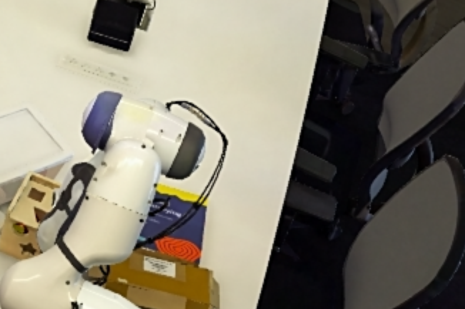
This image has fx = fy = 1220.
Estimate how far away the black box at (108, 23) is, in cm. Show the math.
Actual span ≈ 12.3 cm
Edge pixels: (92, 18), (135, 31)
Span in pixels = √((135 − 92)² + (31 − 18)²) = 45 px
Depth = focal length × actual span ÷ span in pixels = 1220 × 12.3 ÷ 45 = 333.5 cm
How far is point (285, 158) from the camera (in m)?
3.260
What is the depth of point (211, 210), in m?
3.051
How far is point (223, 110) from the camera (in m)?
3.342
